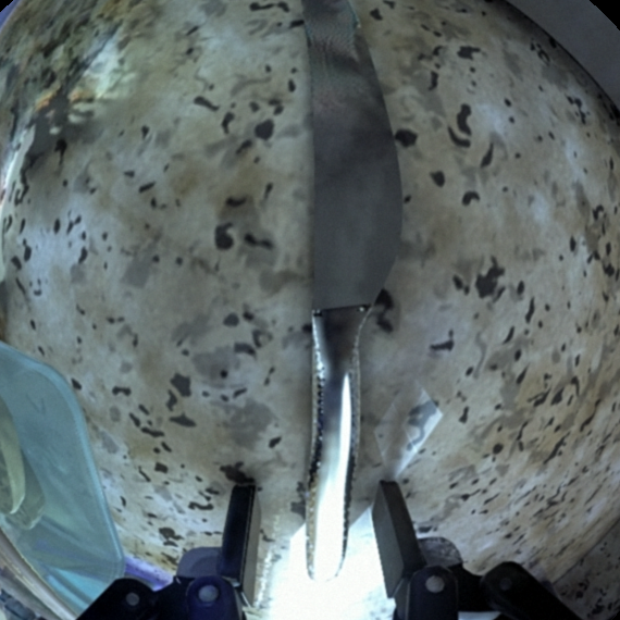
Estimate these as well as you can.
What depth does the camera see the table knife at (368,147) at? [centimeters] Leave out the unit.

6.5

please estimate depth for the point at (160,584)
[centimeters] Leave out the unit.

11.0

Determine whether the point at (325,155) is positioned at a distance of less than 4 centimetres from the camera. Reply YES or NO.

NO.

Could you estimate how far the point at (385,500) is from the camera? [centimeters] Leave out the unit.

7.9

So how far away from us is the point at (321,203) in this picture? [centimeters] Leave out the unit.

6.8

